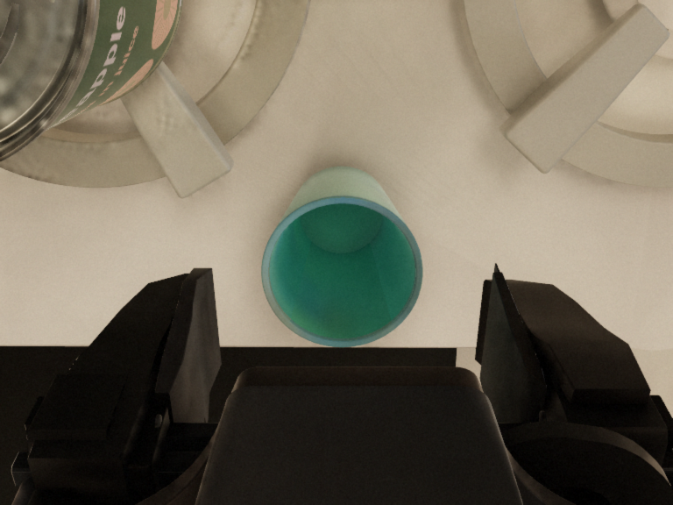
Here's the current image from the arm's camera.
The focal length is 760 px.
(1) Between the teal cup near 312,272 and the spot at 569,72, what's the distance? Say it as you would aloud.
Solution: Ninety millimetres.
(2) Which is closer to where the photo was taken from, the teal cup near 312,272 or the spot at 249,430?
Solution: The spot at 249,430.
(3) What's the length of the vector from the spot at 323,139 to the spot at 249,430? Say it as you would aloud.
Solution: One hundred sixty-nine millimetres.
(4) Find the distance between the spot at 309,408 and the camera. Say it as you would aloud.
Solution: Seventy-four millimetres.
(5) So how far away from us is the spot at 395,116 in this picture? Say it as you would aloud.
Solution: Two hundred thirty millimetres.
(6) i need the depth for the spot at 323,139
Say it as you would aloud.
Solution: Two hundred thirty-two millimetres.
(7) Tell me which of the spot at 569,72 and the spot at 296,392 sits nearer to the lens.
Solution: The spot at 296,392.
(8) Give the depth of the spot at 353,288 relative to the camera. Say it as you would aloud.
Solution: Two hundred twenty millimetres.
